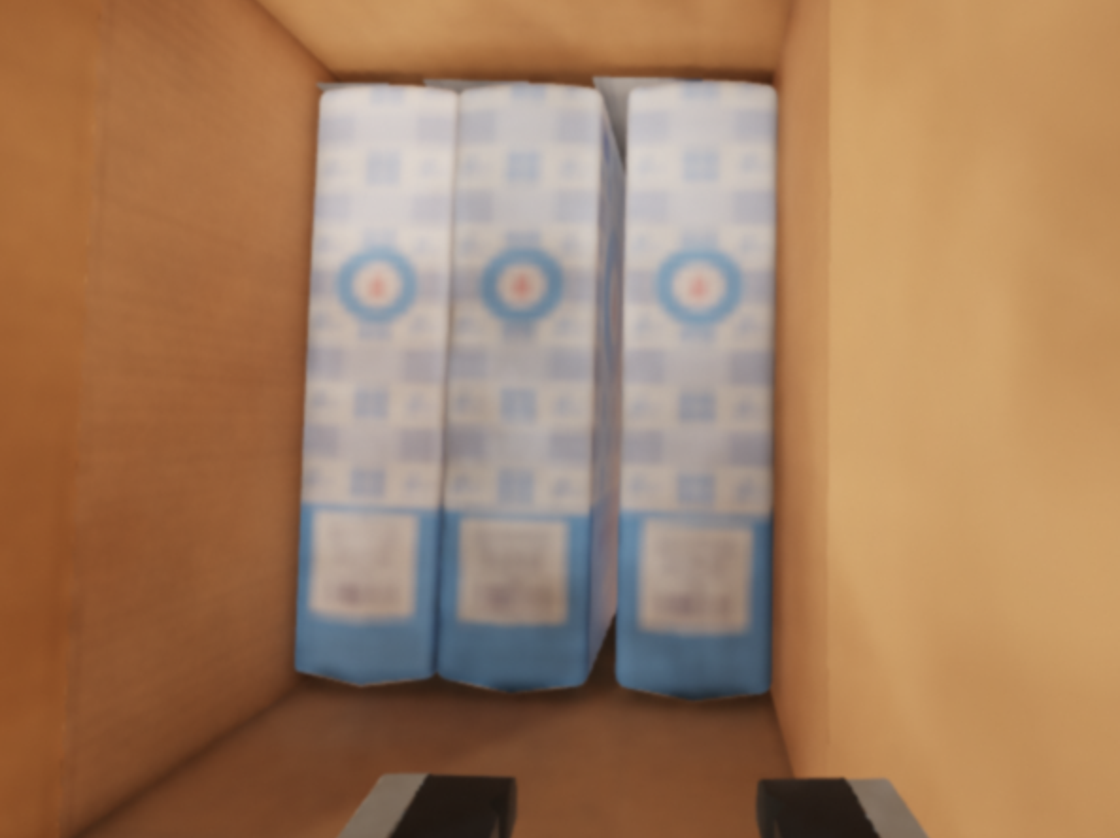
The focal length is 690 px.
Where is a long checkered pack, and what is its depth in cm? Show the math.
Pixel: (686, 536)
Edges: (685, 79), (685, 700)
Size in pixels = 700 - 79 = 621 px
Actual size ≈ 35.2 cm
Depth = focal length * actual size / size in pixels = 690 * 35.2 / 621 = 39.1 cm
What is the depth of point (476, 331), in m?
0.400
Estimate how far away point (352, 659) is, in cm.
39.7
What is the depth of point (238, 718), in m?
0.351
